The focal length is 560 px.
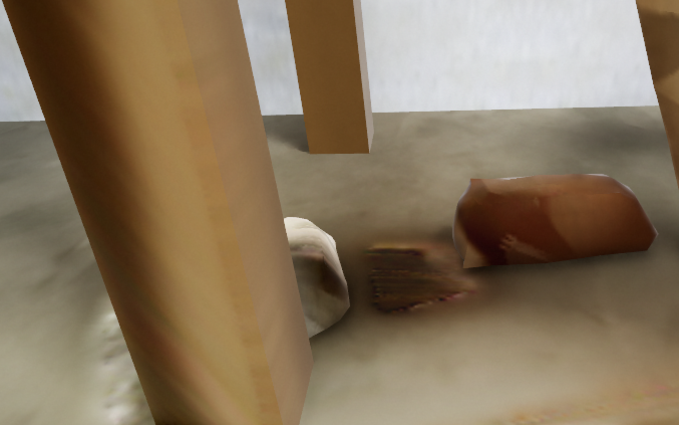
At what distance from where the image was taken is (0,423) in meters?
0.24

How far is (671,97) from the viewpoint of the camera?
0.20m

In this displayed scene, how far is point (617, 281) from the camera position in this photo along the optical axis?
302mm

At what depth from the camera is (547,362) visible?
0.832 ft

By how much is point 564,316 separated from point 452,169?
0.607 feet

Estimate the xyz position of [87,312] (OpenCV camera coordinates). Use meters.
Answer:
(-0.138, 0.055, 0.308)

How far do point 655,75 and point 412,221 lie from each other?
0.19 meters

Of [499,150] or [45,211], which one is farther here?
[499,150]

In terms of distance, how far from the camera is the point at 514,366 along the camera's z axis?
253 mm

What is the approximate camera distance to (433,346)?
0.877 feet

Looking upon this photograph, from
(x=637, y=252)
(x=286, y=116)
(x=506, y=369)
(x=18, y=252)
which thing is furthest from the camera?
(x=286, y=116)

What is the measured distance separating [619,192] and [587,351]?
9.6 centimetres

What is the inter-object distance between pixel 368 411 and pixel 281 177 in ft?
0.82

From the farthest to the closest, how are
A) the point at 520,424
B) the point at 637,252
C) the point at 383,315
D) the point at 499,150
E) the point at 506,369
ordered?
the point at 499,150 > the point at 637,252 > the point at 383,315 > the point at 506,369 > the point at 520,424

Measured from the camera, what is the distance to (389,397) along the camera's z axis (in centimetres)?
24.1

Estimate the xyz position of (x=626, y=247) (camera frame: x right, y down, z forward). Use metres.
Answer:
(0.159, 0.019, 0.314)

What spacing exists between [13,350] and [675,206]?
0.40 metres

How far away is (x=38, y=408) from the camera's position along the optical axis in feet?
0.81

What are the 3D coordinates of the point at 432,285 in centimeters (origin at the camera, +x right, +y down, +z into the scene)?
(5.1, 4.0, 31.0)

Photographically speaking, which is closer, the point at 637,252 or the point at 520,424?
the point at 520,424

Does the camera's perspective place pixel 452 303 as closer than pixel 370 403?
No

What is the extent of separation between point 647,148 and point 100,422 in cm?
43.2

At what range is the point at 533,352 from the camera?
260 mm
